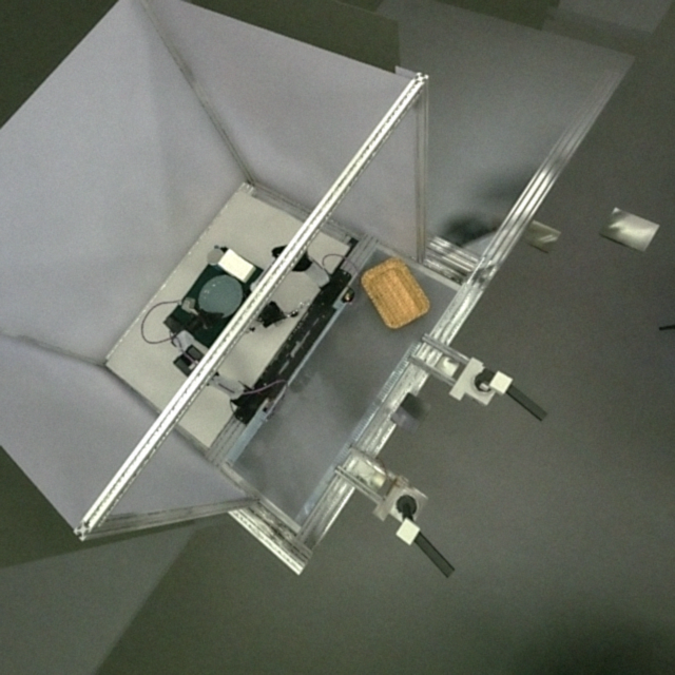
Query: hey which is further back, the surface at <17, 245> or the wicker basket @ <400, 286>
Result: wicker basket @ <400, 286>
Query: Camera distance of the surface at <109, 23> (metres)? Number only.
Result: 1.37
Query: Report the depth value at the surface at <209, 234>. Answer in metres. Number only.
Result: 2.17
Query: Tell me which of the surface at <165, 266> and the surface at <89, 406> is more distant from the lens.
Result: surface at <165, 266>
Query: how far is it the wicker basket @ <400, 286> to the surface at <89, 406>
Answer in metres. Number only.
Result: 1.30
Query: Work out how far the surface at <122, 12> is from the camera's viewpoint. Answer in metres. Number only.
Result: 1.38
